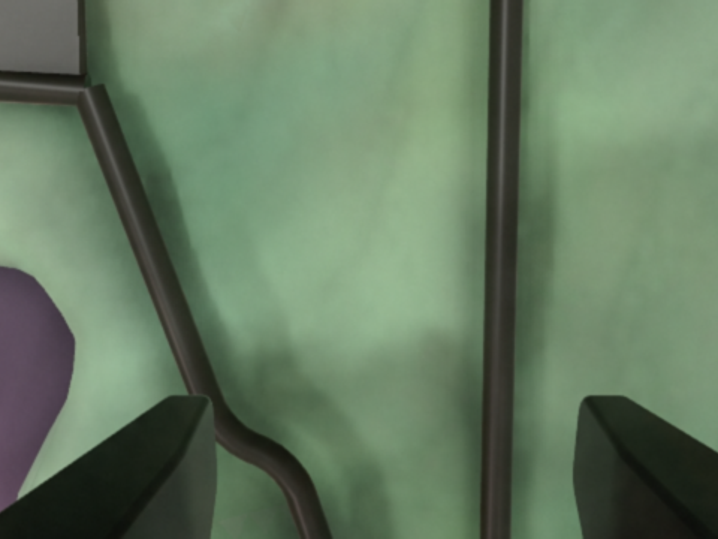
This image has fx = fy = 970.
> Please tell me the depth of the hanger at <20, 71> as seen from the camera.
Roughly 0.173 m from the viewpoint.
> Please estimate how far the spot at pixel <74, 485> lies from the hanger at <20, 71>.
approx 0.121 m
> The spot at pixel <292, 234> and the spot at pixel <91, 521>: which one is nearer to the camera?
The spot at pixel <91, 521> is the nearer one.
